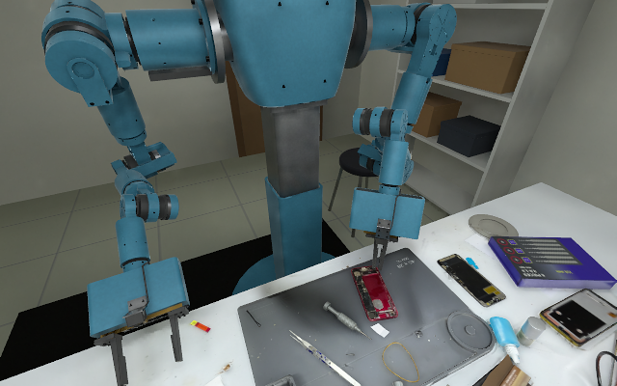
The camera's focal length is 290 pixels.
Input: Now find how far the black phone screen seen at x=450, y=264 is from the purple box seen at x=545, y=256. Tell me briefly.
Output: About 22 cm.
Input: Could you estimate how far the grey repair mat seen at x=399, y=270 is from the camera? Tell me briefly.
Output: Its depth is about 69 cm.
Input: Say the depth of the red smartphone seen at x=371, y=289. Tell me briefly.
Output: 65 cm or so.
